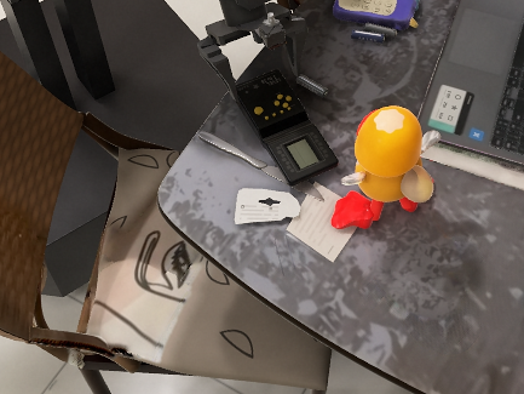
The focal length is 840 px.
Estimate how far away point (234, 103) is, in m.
1.198
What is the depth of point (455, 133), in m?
1.168
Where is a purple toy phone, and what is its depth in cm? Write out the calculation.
Position in the image: (346, 7)
Opposite edges: (335, 2), (415, 12)
Span in the image = sqrt((415 - 335)^2 + (12 - 2)^2) = 81 px
Physical span ≈ 12.3 cm
Depth = focal length * physical span / span in the image = 840 * 12.3 / 81 = 127.6 cm
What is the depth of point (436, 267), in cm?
106.2
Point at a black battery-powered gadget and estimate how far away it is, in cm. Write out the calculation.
Position in the image: (288, 114)
Opposite edges: (260, 142), (305, 112)
Span in the image = sqrt((305 - 260)^2 + (142 - 112)^2) = 54 px
Physical span ≈ 7.7 cm
Depth = focal length * physical span / span in the image = 840 * 7.7 / 54 = 119.8 cm
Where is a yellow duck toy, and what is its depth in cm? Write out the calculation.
Position in the image: (380, 176)
Opposite edges: (355, 164), (433, 185)
Span in the image = sqrt((433 - 355)^2 + (185 - 164)^2) = 81 px
Physical span ≈ 9.8 cm
Depth = focal length * physical span / span in the image = 840 * 9.8 / 81 = 101.6 cm
